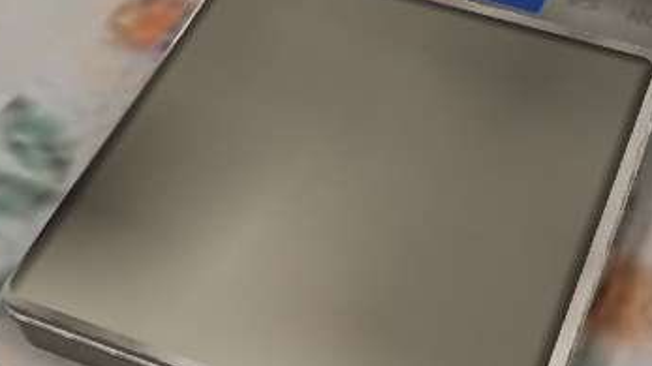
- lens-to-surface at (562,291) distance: 19.1 cm
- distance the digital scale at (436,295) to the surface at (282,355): 3.0 cm
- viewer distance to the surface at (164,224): 20.3 cm
